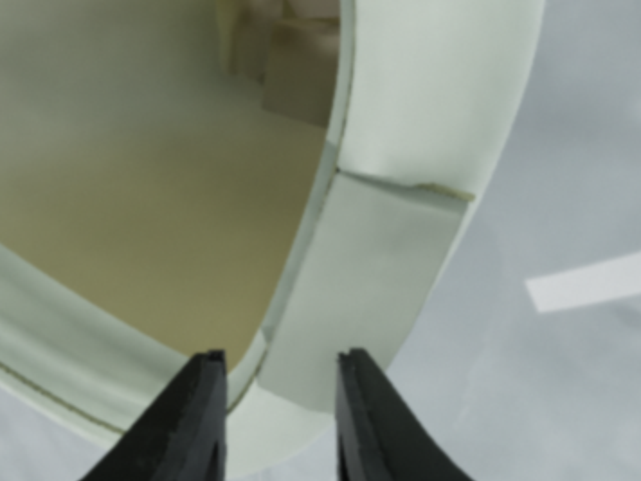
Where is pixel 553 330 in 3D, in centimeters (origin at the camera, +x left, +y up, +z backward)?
(-21.7, -8.3, -54.9)

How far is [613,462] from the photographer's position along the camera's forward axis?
0.58 meters

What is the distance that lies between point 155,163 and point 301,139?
0.458 feet

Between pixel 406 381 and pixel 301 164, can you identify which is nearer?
pixel 301 164

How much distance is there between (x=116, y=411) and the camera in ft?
0.63

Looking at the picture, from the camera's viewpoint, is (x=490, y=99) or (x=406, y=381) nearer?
(x=490, y=99)

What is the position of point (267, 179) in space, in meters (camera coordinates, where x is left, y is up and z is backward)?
(0.037, 0.043, -0.392)

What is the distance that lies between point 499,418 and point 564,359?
3.97 inches

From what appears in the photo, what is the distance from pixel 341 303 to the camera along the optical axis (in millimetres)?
128

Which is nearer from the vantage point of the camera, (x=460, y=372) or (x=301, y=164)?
(x=301, y=164)

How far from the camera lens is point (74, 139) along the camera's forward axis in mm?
342

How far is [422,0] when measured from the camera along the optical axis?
9.8 centimetres

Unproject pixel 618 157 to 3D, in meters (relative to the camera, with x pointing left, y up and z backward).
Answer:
(-0.240, 0.068, -0.468)

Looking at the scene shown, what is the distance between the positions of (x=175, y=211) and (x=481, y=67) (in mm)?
249

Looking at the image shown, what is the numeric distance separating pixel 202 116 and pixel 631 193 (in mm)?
352

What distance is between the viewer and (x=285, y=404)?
0.15 m

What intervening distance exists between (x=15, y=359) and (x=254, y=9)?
13.25 inches

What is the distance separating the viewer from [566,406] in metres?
0.58

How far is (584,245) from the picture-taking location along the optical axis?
1.662 feet

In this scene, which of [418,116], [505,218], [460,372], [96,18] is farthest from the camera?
[460,372]

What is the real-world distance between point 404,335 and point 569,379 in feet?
1.62

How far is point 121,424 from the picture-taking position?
188mm

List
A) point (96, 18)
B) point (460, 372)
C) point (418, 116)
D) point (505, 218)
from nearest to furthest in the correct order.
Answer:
point (418, 116), point (96, 18), point (505, 218), point (460, 372)
